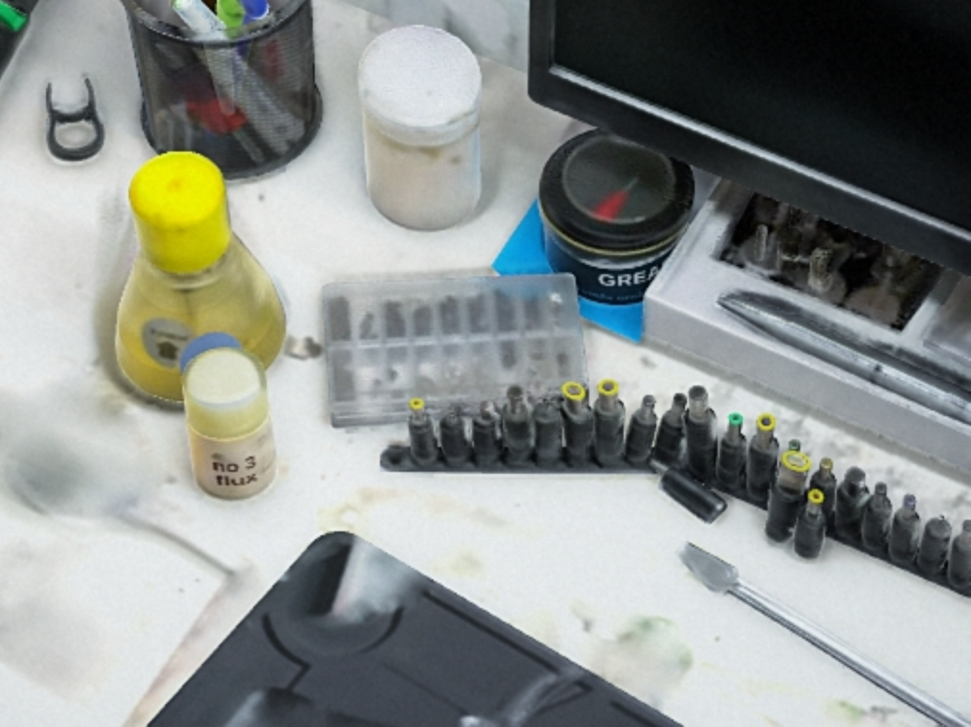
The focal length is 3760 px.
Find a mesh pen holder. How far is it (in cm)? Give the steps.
Location: (196, 60)
Opposite edges: (128, 21), (312, 14)
Size in the image = √((312 − 128)² + (21 − 14)²) = 184 px
Physical size ≈ 8.2 cm
Distance = focal length × physical size / size in the image = 3760 × 8.2 / 184 = 167.6 cm
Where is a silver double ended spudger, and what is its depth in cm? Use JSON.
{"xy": [755, 597], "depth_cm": 155.5}
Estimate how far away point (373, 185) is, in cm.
169.1
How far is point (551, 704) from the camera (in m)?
1.529
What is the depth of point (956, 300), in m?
1.610
